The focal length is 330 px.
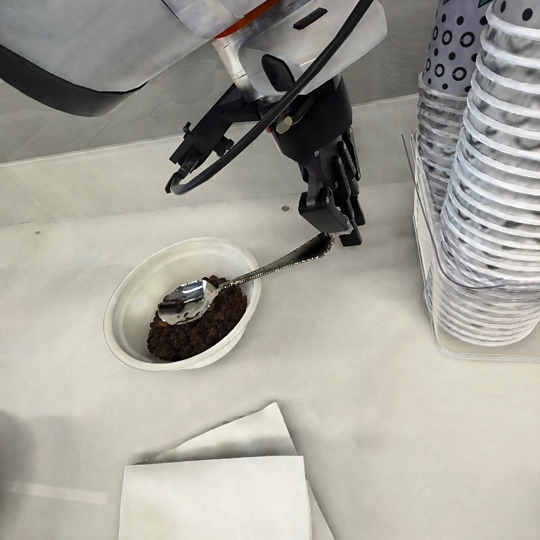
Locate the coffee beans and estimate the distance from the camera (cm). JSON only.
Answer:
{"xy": [157, 333], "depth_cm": 32.4}

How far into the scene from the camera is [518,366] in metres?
0.263

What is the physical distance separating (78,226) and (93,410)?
0.340 m

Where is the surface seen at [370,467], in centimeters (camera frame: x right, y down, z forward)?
(7.4, 14.4, 23.9)

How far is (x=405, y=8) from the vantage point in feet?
1.020

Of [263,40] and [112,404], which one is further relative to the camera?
[112,404]

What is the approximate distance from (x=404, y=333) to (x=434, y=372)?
41mm

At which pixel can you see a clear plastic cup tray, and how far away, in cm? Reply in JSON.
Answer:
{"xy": [462, 328], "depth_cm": 23.8}

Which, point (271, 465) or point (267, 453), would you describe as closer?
point (271, 465)

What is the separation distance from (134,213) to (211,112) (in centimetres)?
30.8

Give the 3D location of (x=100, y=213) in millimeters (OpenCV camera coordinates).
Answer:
(-285, -95, 551)

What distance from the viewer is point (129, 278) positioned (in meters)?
0.344

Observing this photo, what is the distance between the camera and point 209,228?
18.31 inches

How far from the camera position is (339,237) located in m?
0.359

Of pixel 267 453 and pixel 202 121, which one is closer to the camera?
pixel 267 453

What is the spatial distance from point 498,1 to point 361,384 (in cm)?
25.6

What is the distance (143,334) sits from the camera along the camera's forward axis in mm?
340

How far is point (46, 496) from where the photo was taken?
0.900 feet

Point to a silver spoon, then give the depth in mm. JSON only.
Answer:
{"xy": [323, 242], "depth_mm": 273}

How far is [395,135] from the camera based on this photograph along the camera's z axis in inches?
15.61
